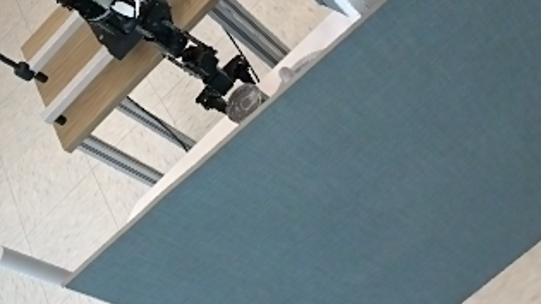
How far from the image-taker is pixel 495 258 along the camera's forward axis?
4.530 ft

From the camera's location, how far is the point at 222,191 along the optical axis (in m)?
0.897

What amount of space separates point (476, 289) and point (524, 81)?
54.8cm

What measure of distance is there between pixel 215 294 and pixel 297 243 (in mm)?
137

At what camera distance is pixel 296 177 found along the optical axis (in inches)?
37.17

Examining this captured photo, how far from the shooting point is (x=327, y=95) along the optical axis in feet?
2.827

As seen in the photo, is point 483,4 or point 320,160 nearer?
point 483,4

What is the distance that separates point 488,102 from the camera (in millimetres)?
1022

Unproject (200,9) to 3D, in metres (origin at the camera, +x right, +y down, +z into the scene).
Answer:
(-0.125, -0.252, 1.283)

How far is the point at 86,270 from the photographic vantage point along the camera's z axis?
884 mm

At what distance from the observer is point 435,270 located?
1.305 meters

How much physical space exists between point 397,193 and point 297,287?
8.38 inches

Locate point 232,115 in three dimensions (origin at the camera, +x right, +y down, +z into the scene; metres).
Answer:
(-0.060, -0.057, 1.164)

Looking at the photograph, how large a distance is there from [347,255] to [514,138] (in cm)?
30.5

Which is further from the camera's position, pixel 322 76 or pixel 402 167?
pixel 402 167

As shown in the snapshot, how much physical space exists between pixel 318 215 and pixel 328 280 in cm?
17.9

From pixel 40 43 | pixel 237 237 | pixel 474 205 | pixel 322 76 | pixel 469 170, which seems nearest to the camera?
pixel 322 76

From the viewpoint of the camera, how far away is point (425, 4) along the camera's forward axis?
830mm

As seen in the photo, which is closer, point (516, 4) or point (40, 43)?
point (516, 4)

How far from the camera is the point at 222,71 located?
3.715 ft

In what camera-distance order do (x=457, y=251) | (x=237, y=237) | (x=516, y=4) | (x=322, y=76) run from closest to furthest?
(x=322, y=76) < (x=516, y=4) < (x=237, y=237) < (x=457, y=251)

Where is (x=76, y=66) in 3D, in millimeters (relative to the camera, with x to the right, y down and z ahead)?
(-383, -169, 1422)

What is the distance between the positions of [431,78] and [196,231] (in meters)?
0.353
